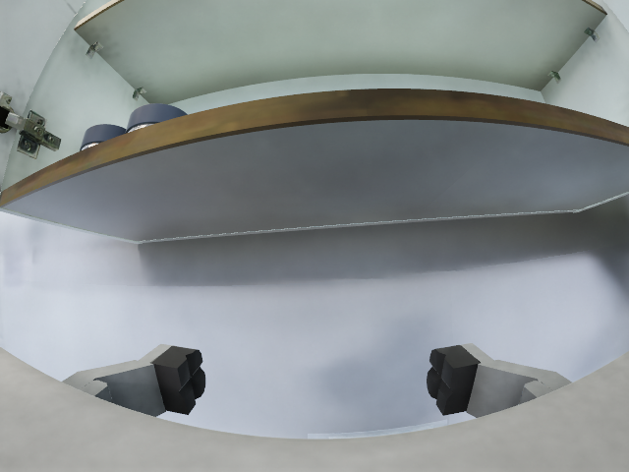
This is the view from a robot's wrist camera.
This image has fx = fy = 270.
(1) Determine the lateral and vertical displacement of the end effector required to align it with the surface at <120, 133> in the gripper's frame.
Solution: left: 10.2 in, up: 6.8 in
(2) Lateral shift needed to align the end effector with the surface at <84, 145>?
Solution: left: 12.1 in
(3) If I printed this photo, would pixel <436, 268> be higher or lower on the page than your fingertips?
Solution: higher
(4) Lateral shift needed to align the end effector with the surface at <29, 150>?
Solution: left: 14.1 in
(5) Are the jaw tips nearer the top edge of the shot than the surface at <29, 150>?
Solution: no
